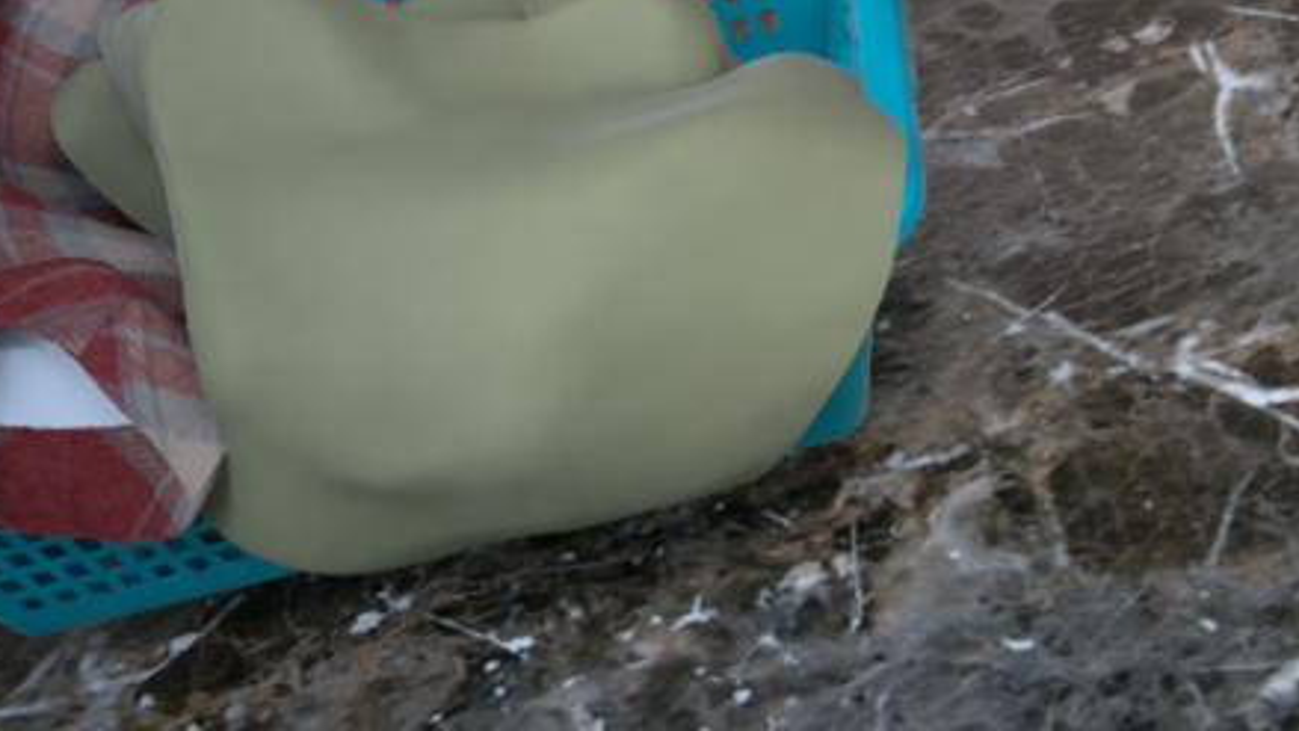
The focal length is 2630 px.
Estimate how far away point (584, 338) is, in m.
0.664
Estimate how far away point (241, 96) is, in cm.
70.5
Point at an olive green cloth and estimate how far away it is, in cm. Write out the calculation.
Pixel: (587, 146)
Endpoints: (186, 315), (829, 62)
Span in the image = sqrt((829 - 186)^2 + (315 - 62)^2) = 691 px
Actual span ≈ 19.0 cm
Depth = focal length * actual span / span in the image = 2630 * 19.0 / 691 = 72.3 cm
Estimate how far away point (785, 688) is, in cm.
79.7
